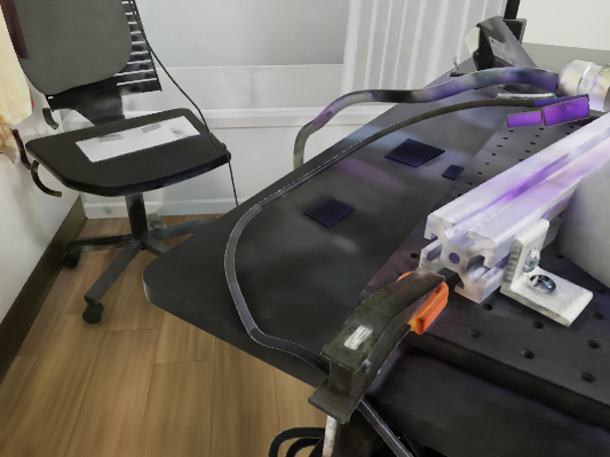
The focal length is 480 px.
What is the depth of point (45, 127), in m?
1.519
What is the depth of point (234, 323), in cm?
27.1
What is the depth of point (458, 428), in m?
0.213
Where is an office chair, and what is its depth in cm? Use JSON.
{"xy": [69, 58], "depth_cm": 132.2}
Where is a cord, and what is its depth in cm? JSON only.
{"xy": [235, 291], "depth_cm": 26.8}
